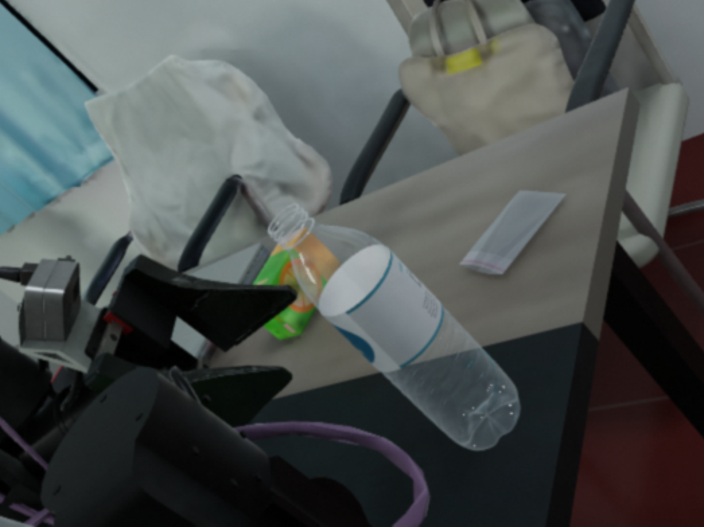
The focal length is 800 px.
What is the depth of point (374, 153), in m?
1.48
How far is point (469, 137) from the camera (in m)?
1.53
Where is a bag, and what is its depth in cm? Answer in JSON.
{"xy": [485, 42], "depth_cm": 140.3}
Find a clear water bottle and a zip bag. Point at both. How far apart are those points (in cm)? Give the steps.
Clear water bottle: pixel (479, 395), depth ≈ 54.5 cm
Zip bag: pixel (506, 229), depth ≈ 75.1 cm
Offset in the image plane ≈ 11.5 cm
Depth offset = 75.1 - 54.5 = 20.6 cm
Straight-line distance = sqrt(offset in the image plane^2 + depth offset^2) = sqrt(11.5^2 + 20.6^2) = 23.6 cm
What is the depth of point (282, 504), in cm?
29.4
